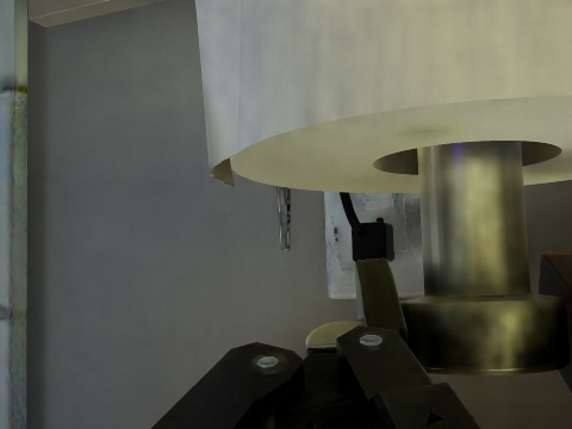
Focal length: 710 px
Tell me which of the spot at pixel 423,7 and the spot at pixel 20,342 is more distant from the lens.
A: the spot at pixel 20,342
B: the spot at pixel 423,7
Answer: A
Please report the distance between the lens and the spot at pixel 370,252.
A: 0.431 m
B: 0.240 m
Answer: A
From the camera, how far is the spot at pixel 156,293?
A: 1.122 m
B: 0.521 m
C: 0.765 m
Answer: B
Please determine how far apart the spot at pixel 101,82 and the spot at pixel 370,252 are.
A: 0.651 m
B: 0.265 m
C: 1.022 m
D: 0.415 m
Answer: B
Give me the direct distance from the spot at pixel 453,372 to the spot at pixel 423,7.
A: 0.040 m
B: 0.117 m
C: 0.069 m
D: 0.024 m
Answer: C
